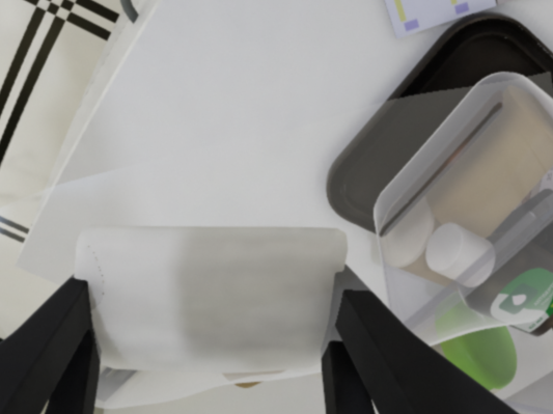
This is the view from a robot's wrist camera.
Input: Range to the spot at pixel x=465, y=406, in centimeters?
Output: It's 6.4 centimeters away.
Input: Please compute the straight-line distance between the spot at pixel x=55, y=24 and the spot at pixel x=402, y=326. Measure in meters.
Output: Roughly 0.907 meters.
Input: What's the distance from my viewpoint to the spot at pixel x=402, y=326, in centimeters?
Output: The depth is 8.5 centimeters.
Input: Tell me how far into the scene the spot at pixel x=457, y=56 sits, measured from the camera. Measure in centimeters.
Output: I'd estimate 21.8 centimeters.
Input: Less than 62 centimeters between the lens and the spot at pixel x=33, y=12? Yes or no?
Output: No.
